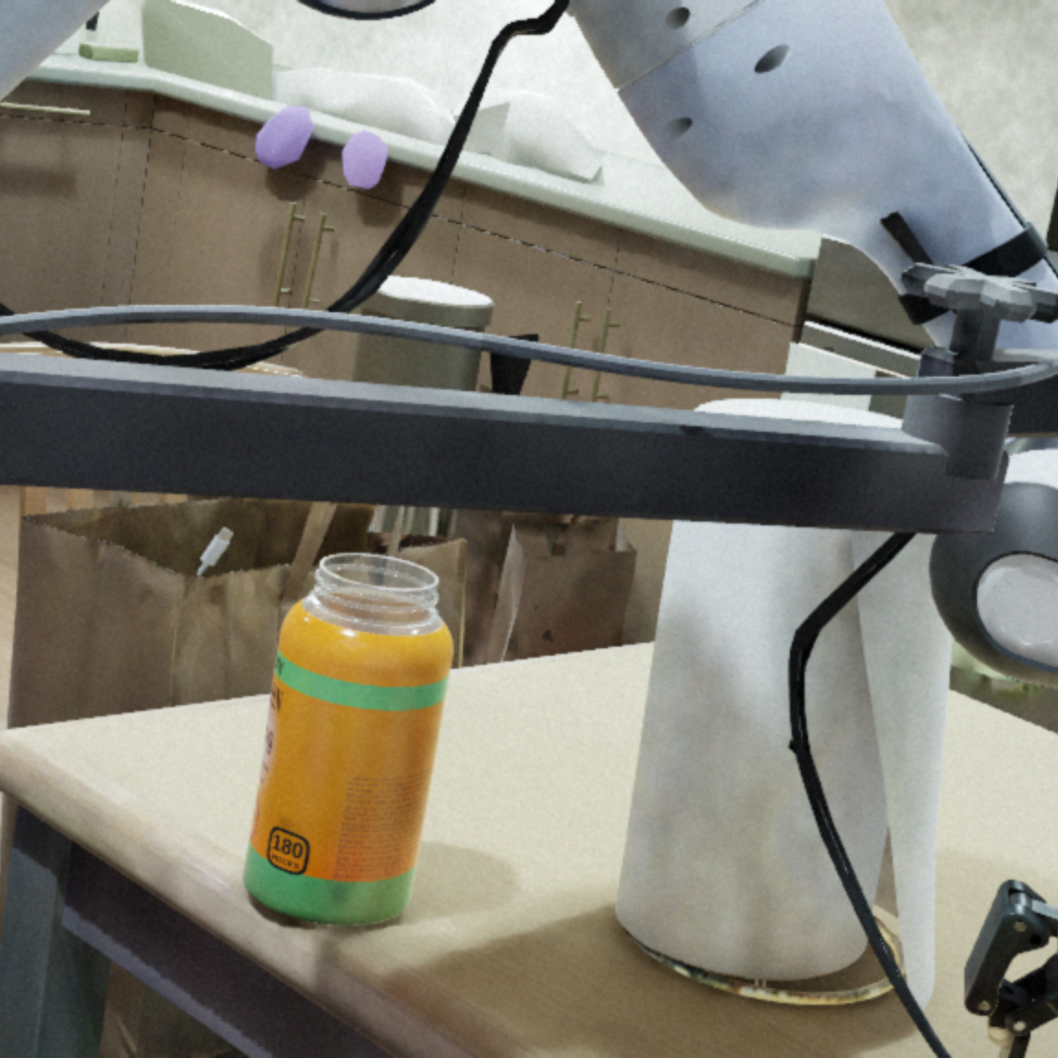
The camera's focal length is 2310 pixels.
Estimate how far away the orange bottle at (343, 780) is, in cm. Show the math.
Real size: about 19.1 cm
Opposite edges: (320, 923), (381, 556)
Size in the image = sqrt((381 - 320)^2 + (923 - 556)^2) = 372 px
Depth = focal length * real size / size in the image = 2310 * 19.1 / 372 = 118.6 cm
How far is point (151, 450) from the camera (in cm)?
49.0
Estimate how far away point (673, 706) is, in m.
1.19
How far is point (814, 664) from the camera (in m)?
1.15
